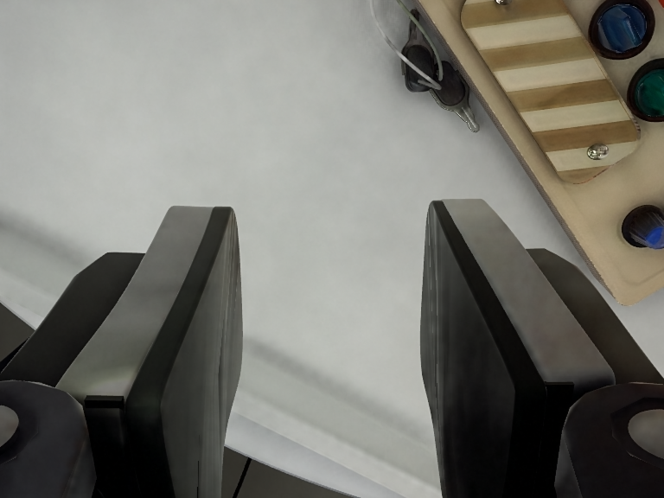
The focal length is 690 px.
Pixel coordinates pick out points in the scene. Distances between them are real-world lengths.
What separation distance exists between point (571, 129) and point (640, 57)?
0.035 m

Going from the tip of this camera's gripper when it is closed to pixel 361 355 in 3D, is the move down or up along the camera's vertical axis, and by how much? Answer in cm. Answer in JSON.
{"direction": "down", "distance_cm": 4.8}

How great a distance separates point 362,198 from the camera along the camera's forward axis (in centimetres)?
30.8

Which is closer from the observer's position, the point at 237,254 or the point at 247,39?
the point at 237,254

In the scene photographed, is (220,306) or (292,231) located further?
(292,231)

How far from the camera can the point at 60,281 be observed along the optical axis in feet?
1.011

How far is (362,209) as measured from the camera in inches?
12.17

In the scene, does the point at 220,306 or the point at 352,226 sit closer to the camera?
the point at 220,306

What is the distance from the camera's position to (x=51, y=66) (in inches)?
11.75

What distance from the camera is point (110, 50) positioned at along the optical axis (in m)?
0.295

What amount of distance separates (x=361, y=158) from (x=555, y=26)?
0.095 meters

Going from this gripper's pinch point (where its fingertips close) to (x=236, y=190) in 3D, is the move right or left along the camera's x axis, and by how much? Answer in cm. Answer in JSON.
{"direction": "left", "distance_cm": 4.2}

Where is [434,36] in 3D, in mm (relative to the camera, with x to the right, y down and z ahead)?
(42, -88, 287)

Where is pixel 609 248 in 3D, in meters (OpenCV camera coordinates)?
(0.110, 0.000, 0.276)

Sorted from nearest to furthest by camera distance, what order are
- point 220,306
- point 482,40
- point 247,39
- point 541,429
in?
point 541,429 → point 220,306 → point 482,40 → point 247,39

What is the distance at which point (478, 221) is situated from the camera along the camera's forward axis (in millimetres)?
67

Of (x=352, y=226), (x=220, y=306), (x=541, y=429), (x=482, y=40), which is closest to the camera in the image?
(x=541, y=429)

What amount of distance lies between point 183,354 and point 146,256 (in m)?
0.016

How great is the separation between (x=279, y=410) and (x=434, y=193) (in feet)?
0.390

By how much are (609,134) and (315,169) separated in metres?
0.121

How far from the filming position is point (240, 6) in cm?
28.8

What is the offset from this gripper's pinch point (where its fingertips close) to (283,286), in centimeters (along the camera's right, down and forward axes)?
(-2.2, 1.4, 24.0)

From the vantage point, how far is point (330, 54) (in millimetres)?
291

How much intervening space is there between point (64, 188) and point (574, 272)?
288 mm

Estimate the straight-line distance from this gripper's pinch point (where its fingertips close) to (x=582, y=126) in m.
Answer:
0.206

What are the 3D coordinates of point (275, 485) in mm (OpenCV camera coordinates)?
(-98, 411, 1208)

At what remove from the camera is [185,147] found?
30.5cm
